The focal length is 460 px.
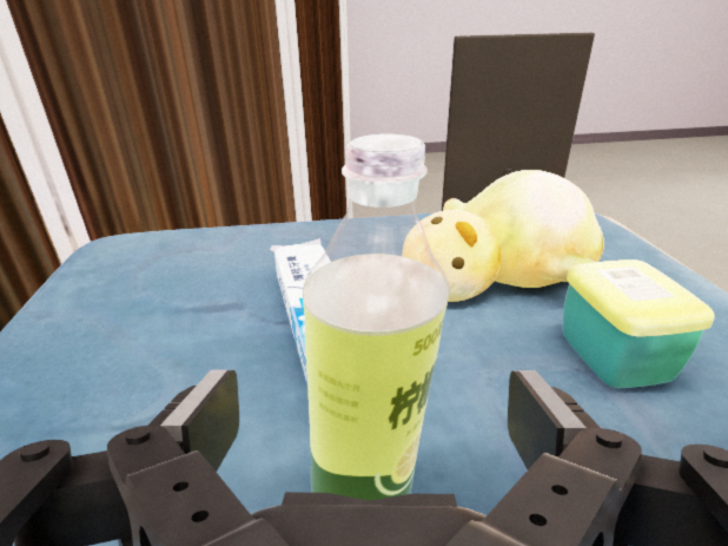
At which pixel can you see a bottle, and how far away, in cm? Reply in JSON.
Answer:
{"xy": [364, 439], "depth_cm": 20.5}

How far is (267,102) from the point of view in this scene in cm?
106.8

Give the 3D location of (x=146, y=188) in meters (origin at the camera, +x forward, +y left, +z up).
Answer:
(0.921, 0.438, 0.171)

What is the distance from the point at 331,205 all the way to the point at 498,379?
3.995 feet

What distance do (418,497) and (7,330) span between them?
488mm

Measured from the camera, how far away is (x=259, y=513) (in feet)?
0.253

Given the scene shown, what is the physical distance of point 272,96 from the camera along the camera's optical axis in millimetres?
1073

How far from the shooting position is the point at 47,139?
76.3cm

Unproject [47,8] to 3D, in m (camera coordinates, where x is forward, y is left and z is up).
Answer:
(0.716, 0.494, 0.412)

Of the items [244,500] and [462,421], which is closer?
[244,500]

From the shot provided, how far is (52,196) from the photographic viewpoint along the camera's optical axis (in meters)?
0.794

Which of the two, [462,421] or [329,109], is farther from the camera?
[329,109]

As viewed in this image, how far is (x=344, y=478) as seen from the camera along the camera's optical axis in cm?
22.4

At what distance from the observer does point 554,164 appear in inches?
50.37

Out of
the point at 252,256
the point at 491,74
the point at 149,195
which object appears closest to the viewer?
the point at 252,256

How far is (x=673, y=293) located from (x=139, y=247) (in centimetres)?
57.0

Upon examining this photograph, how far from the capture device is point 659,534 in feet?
0.296

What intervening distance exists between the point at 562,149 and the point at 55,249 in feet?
4.016
